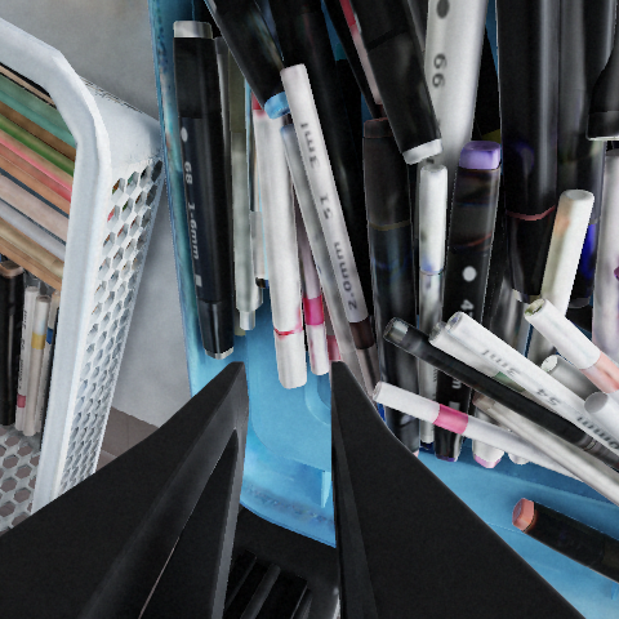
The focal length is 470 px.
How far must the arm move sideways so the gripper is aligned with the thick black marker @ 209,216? 0.043 m to the left
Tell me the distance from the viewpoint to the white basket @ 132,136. 0.198 m
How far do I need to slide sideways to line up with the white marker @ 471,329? 0.058 m to the right
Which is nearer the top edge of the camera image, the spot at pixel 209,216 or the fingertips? the spot at pixel 209,216
